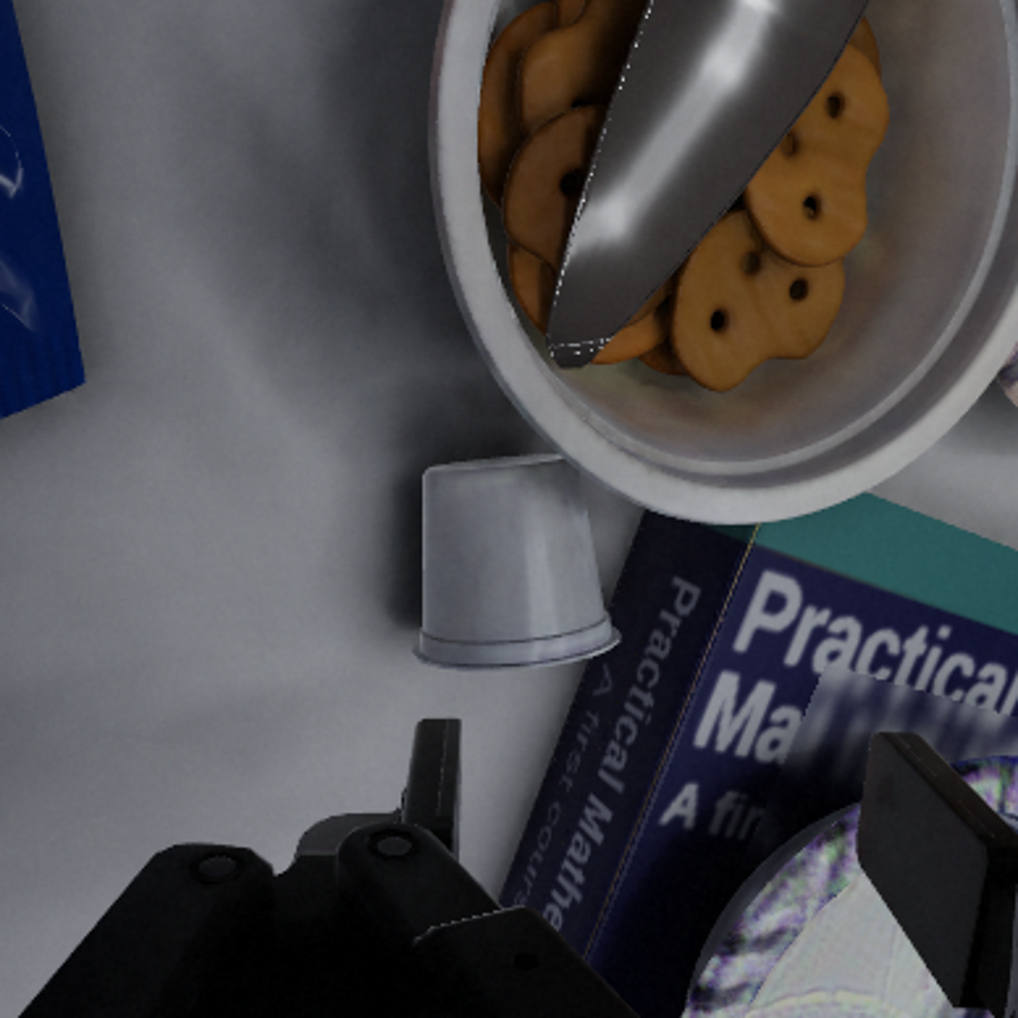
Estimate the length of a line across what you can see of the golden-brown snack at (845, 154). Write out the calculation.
Real span ≈ 4.8 cm
Edge pixels: (774, 254), (886, 97)
Apparent span = √((886 - 774)² + (254 - 97)²) = 193 px
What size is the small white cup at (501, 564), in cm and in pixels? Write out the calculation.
Real span ≈ 4.0 cm
Edge pixels: (422, 572), (595, 555)
Apparent span = √((595 - 422)² + (572 - 555)²) = 174 px
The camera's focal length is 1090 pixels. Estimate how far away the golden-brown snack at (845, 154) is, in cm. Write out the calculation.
Distance from the camera = focal length × real span / apparent span = 1090 × 4.8 / 193 = 27.1 cm
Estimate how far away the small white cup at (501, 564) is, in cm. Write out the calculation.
Distance from the camera = focal length × real span / apparent span = 1090 × 4.0 / 174 = 25.1 cm
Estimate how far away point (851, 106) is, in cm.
25.4
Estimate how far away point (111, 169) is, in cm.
22.9
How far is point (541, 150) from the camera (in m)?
0.232
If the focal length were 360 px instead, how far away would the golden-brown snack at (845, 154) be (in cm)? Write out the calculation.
Distance from the camera = focal length × real span / apparent span = 360 × 4.8 / 193 = 9.0 cm
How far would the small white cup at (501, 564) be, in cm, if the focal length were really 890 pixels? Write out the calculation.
Distance from the camera = focal length × real span / apparent span = 890 × 4.0 / 174 = 20.5 cm
